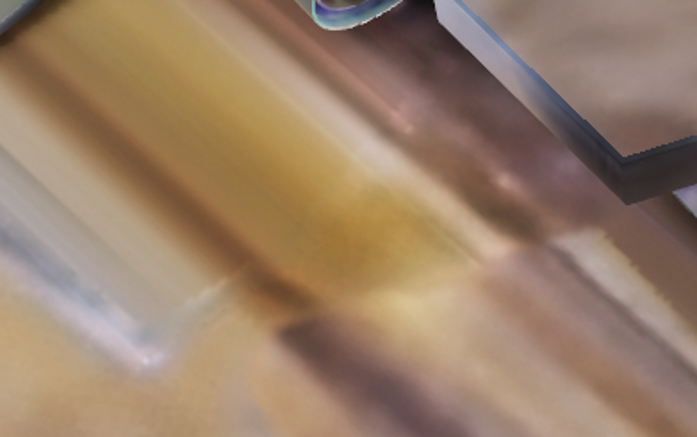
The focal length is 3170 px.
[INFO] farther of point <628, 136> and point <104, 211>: Point <104, 211>
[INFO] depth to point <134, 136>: 74.1 cm
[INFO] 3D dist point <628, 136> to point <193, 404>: 14.8 cm
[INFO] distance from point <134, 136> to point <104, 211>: 2.0 cm
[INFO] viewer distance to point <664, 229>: 72.5 cm
